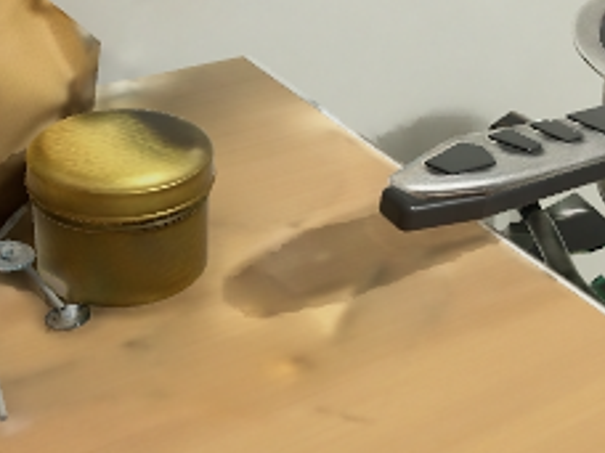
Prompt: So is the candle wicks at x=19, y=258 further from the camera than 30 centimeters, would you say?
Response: yes

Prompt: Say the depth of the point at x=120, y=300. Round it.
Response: 42 centimeters

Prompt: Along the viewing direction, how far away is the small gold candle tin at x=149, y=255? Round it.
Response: 41 centimeters

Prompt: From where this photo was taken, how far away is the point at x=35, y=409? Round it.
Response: 38 centimeters

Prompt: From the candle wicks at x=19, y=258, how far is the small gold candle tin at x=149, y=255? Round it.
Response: 6 centimeters

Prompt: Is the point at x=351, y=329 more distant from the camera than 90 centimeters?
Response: no

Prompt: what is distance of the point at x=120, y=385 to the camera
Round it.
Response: 39 centimeters

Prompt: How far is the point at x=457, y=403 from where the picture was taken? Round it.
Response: 39 centimeters

